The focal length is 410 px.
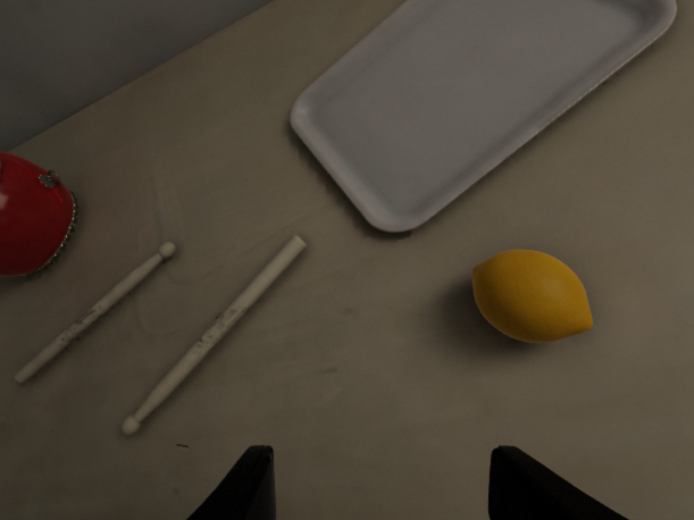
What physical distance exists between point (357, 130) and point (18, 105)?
1.725 feet

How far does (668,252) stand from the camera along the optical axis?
24.8 centimetres

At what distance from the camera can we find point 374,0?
422mm

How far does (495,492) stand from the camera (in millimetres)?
105

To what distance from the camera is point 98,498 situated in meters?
0.336

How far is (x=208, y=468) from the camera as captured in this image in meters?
0.308

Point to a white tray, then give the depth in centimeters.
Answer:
(519,40), 33.5 centimeters

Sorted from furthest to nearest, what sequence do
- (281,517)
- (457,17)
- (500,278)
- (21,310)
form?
(21,310) → (457,17) → (281,517) → (500,278)

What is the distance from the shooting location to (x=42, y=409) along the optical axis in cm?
39.9

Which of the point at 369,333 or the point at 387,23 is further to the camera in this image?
the point at 387,23

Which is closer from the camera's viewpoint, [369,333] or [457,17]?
[369,333]

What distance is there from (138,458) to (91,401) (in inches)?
3.39

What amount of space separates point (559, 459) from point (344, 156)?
0.270 m

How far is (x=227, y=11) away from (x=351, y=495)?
534 mm

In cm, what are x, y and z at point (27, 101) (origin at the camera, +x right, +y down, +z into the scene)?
(-45.5, -22.4, 55.8)

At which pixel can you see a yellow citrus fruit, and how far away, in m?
(513,278), 0.225 m

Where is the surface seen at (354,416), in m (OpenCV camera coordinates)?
(0.004, 0.108, 0.281)

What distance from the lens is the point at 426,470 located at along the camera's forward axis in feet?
0.832

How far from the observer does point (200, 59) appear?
0.508 m
